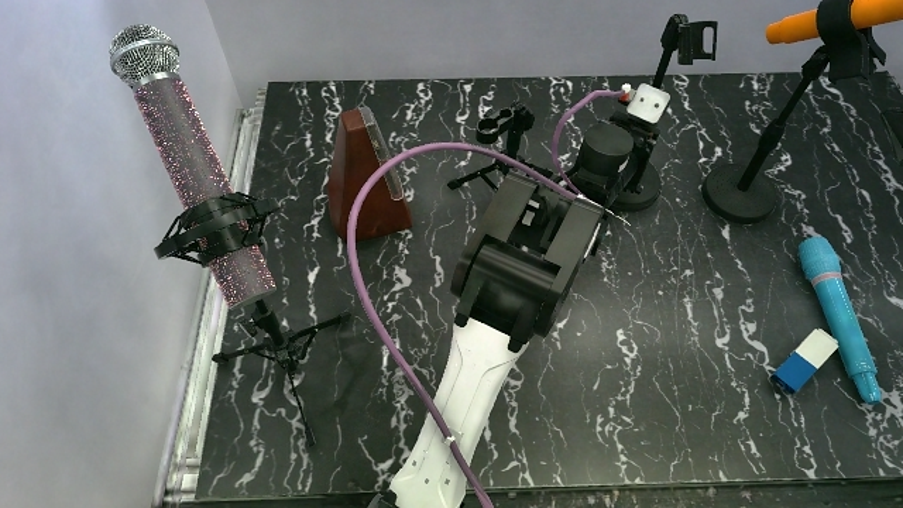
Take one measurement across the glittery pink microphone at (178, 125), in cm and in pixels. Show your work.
True size ≈ 14.6 cm
Edge pixels: (128, 27), (214, 197)
Size in the image = √((214 − 128)² + (197 − 27)²) = 191 px
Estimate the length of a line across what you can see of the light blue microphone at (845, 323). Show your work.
True size ≈ 23.1 cm
Edge pixels: (809, 238), (879, 401)
Size in the image = √((879 − 809)² + (401 − 238)²) = 177 px
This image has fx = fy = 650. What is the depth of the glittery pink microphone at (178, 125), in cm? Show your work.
Depth = focal length × true size ÷ size in the image = 650 × 14.6 ÷ 191 = 49.7 cm
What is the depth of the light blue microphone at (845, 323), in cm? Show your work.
Depth = focal length × true size ÷ size in the image = 650 × 23.1 ÷ 177 = 84.8 cm
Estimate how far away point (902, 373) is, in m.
0.847
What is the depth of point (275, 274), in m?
0.926
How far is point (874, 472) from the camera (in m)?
0.777
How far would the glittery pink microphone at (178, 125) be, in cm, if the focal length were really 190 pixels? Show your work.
Depth = focal length × true size ÷ size in the image = 190 × 14.6 ÷ 191 = 14.5 cm
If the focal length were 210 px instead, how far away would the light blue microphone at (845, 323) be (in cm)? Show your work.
Depth = focal length × true size ÷ size in the image = 210 × 23.1 ÷ 177 = 27.4 cm
